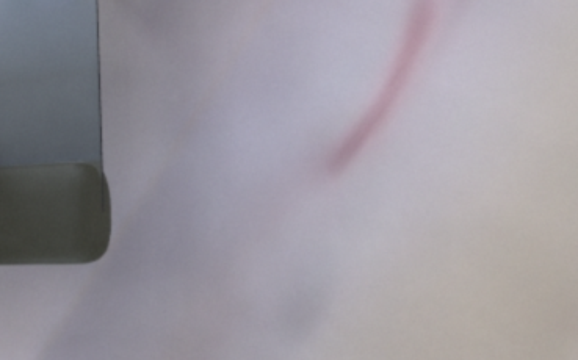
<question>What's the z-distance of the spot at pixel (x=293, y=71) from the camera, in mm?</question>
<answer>188</answer>
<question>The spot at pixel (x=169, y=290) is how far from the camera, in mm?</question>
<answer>202</answer>
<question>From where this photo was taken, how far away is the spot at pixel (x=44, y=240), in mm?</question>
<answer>192</answer>
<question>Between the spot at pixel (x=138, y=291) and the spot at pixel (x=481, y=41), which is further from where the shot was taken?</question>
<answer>spot at pixel (x=138, y=291)</answer>
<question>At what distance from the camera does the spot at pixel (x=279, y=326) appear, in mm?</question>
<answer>190</answer>
